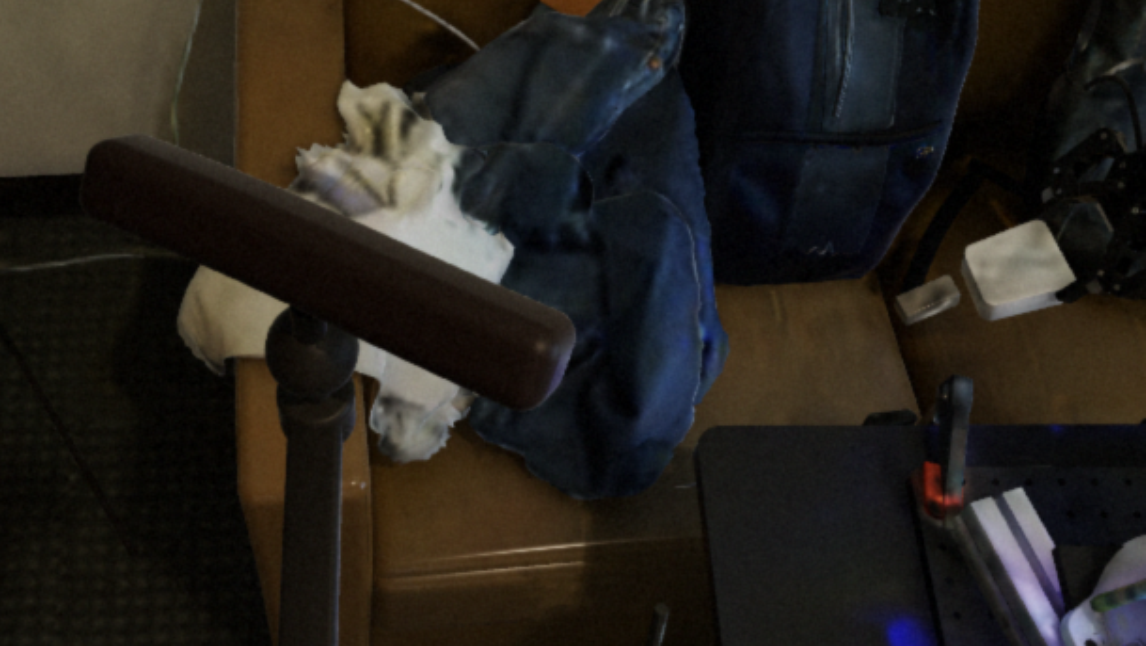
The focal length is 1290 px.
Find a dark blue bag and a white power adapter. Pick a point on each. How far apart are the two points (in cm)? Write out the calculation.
Dark blue bag: pixel (785, 0), depth: about 119.1 cm
White power adapter: pixel (1028, 274), depth: about 112.6 cm
Gap in the image plane: about 31.9 cm
Depth gap = 119.1 - 112.6 = 6.5 cm
Total distance = sqrt(gap in the image plane^2 + depth gap^2) = sqrt(31.9^2 + 6.5^2) = 32.6 cm
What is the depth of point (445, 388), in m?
1.152
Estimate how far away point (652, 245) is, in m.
1.191
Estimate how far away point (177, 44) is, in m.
1.640
